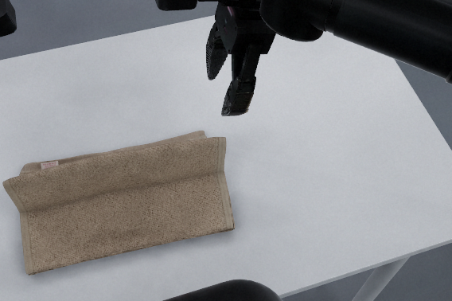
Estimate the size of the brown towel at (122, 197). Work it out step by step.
True size ≈ 33.3 cm
Endpoints: (19, 221), (225, 175)
Size in pixels = sqrt((225 - 19)^2 + (221 - 175)^2) = 211 px
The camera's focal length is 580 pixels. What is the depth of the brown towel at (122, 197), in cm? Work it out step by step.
Depth = focal length * true size / size in pixels = 580 * 33.3 / 211 = 91.5 cm
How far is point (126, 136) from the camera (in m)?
1.055
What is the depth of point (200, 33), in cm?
120.4
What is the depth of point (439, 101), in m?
2.115
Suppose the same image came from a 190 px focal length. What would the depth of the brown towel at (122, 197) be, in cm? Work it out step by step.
Depth = focal length * true size / size in pixels = 190 * 33.3 / 211 = 30.0 cm
